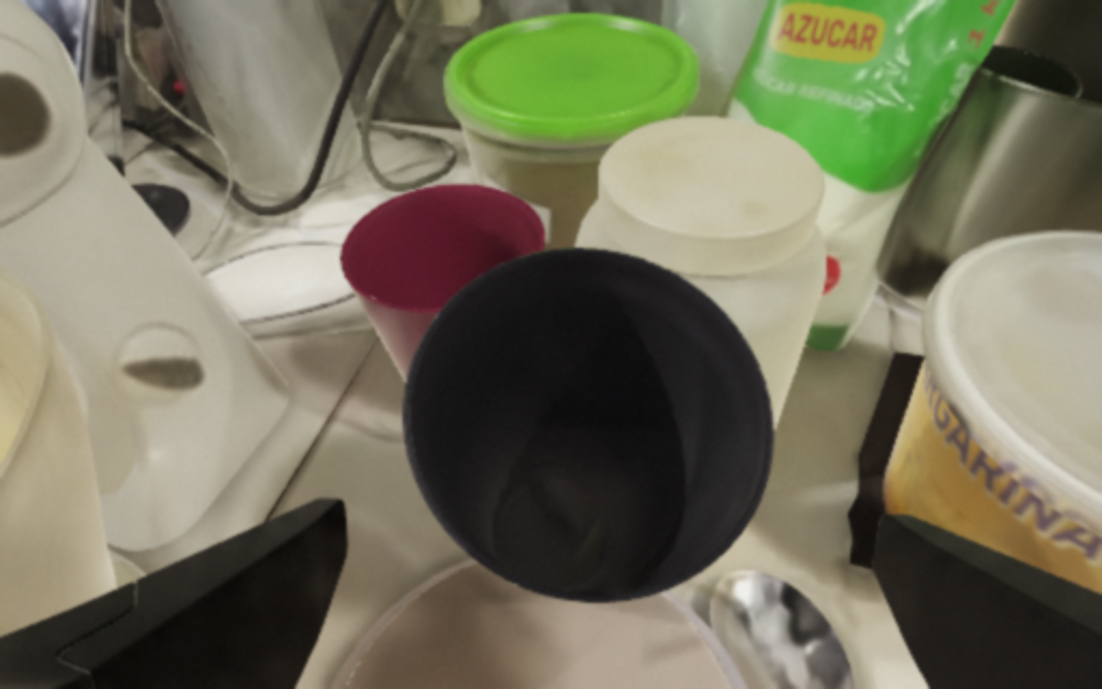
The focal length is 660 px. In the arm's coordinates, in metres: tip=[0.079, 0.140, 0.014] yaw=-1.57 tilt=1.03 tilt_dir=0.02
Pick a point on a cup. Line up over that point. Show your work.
Cup: at (586, 380)
Spot straight below the gripper: (605, 593)
Gap right in the image ≈ -0.003 m
Gap up in the image ≈ 0.082 m
Image right, in the arm's axes = (cos(yaw), sin(yaw)) = (cos(-1.57), sin(-1.57)) = (0.001, -1.000)
Image up, in the arm's axes = (-sin(yaw), cos(yaw)) = (1.000, 0.001)
Move = gap right * image right + gap up * image up = -0.003 * (0.001, -1.000) + 0.082 * (1.000, 0.001) = (0.082, 0.003) m
Goal = tip + move = (0.079, 0.140) + (0.082, 0.003) = (0.161, 0.143) m
Distance to move = sqrt(0.082^2 + 0.003^2) = 0.082 m
Lined up already (within 0.02 m)? 0.082 >= 0.02, so no
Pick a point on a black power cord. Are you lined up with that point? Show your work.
Black power cord: at (338, 100)
Spot straight below the gripper: (605, 593)
Gap right in the image ≈ -0.161 m
Gap up in the image ≈ 0.356 m
Image right, in the arm's axes = (cos(yaw), sin(yaw)) = (cos(-1.57), sin(-1.57)) = (0.001, -1.000)
Image up, in the arm's axes = (-sin(yaw), cos(yaw)) = (1.000, 0.001)
Move = gap right * image right + gap up * image up = -0.161 * (0.001, -1.000) + 0.356 * (1.000, 0.001) = (0.356, 0.161) m
Goal = tip + move = (0.079, 0.140) + (0.356, 0.161) = (0.435, 0.301) m
Distance to move = sqrt(0.356^2 + 0.161^2) = 0.391 m
Lined up (within 0.02 m)? 0.391 >= 0.02, so no
